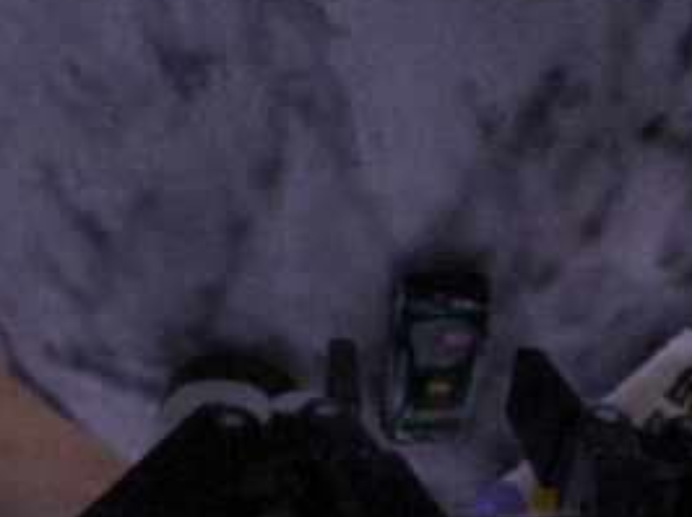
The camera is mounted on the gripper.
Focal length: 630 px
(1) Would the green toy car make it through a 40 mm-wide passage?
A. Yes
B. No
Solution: A. Yes
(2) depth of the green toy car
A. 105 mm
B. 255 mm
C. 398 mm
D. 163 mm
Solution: D. 163 mm
